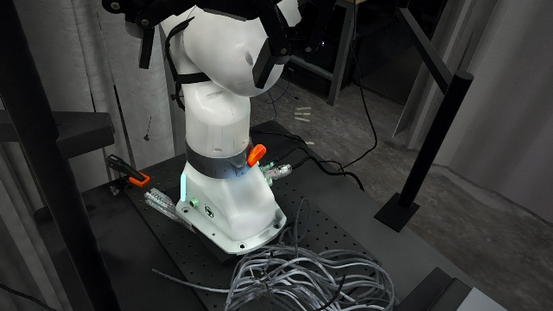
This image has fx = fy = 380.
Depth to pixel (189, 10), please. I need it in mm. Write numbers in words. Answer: Five hundred twenty-two millimetres.
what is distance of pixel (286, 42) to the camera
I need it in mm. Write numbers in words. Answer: Two hundred eighty-five millimetres.
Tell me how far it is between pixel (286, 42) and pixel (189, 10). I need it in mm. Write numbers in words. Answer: Two hundred ninety-two millimetres.
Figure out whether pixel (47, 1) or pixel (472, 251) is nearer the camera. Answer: Pixel (47, 1).
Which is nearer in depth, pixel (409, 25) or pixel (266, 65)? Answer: Pixel (266, 65).
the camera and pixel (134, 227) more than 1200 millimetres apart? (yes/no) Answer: No.
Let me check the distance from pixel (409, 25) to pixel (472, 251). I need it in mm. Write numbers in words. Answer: One thousand four hundred thirty-seven millimetres.
